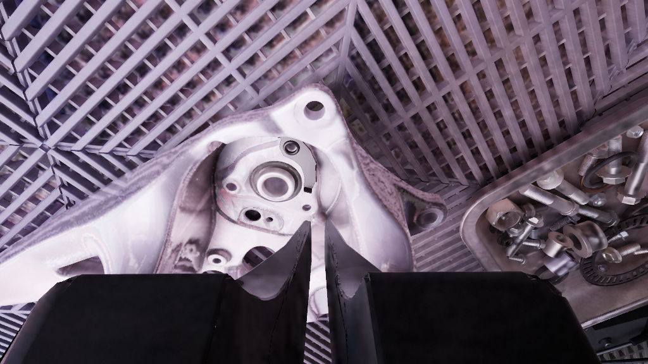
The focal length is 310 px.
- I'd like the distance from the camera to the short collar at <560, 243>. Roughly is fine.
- Approximately 29 cm.
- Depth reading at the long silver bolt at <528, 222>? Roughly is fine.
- Approximately 28 cm.
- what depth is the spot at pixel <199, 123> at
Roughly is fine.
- Approximately 22 cm.
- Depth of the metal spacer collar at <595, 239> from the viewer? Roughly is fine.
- Approximately 28 cm.
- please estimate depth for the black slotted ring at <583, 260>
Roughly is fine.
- Approximately 32 cm.
